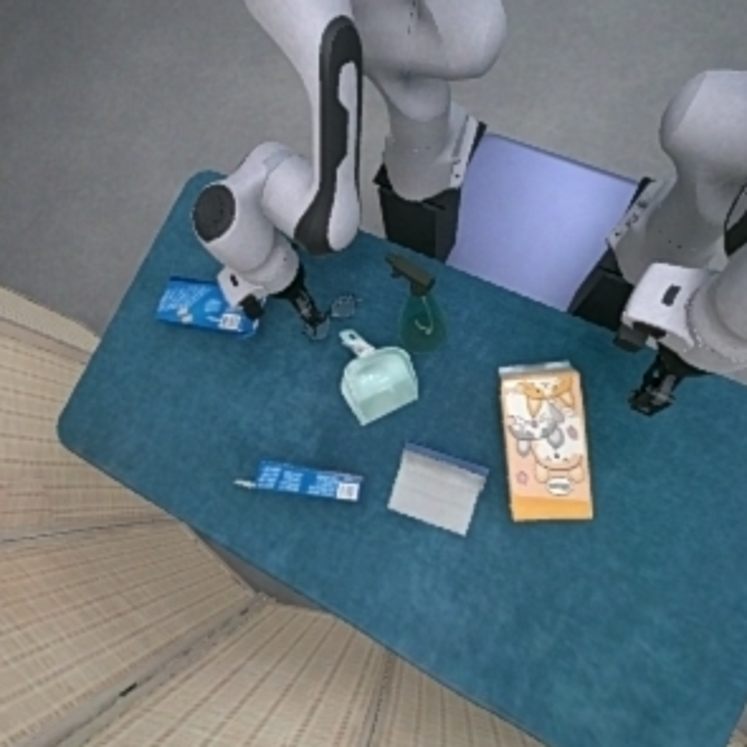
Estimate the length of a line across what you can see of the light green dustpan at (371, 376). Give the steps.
Real size ≈ 15.0 cm
Edge pixels: (342, 378), (415, 375)
Size in the image = √((415 − 342)² + (378 − 375)²) = 73 px
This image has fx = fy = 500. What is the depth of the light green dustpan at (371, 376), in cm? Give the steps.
Depth = focal length × real size ÷ size in the image = 500 × 15.0 ÷ 73 = 102.7 cm
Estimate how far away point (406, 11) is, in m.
0.692
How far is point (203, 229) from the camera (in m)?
0.628
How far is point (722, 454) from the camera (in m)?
0.896
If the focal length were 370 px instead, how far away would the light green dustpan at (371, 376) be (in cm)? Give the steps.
Depth = focal length × real size ÷ size in the image = 370 × 15.0 ÷ 73 = 76.0 cm
